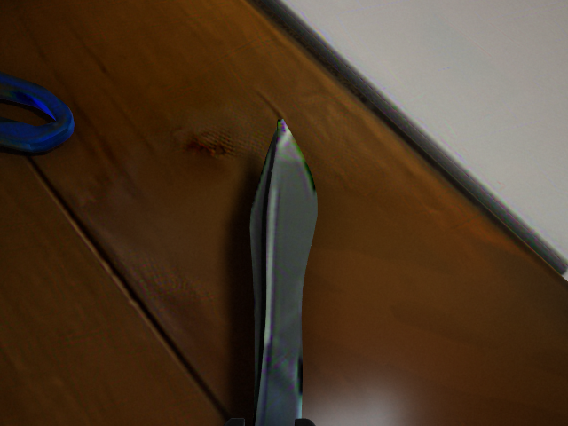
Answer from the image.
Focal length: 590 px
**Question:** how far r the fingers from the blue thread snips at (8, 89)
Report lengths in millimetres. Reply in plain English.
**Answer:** From the fingertips, the distance to the blue thread snips at (8, 89) comes to 121 millimetres.

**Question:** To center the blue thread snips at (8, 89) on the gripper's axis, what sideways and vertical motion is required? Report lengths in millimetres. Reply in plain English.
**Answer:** The alignment correction needed for the blue thread snips at (8, 89) in the tool frame is 74 millimetres to the left and 55 millimetres up.

